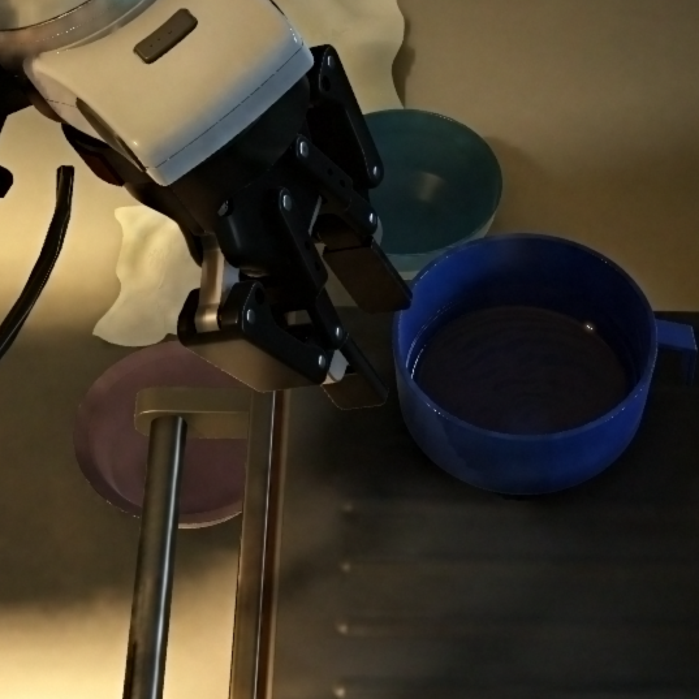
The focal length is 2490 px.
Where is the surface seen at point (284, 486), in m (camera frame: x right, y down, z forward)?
(-0.027, 0.056, 1.020)

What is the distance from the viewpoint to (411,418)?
1008 millimetres

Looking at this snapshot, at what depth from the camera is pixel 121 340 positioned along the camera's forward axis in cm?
138.6

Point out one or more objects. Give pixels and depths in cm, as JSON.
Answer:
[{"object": "blue mug", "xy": [516, 410], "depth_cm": 102.8}]

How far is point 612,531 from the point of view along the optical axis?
1002 millimetres

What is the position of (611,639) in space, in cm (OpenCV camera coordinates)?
(10.2, 11.3, 97.0)

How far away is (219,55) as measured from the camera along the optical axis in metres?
0.769

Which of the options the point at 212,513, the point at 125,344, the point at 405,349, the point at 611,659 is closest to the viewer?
the point at 611,659

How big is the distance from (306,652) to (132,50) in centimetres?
29.0

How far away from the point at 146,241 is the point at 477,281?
41.1 centimetres

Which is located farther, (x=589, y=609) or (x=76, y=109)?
(x=589, y=609)

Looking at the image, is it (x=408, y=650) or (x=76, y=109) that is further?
(x=408, y=650)

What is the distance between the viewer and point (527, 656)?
3.171 ft

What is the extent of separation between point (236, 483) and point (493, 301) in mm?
305

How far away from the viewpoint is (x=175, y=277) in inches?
55.04

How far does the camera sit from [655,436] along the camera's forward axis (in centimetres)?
103.1

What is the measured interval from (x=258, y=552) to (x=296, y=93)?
227 mm

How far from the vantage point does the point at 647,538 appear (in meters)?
1.000
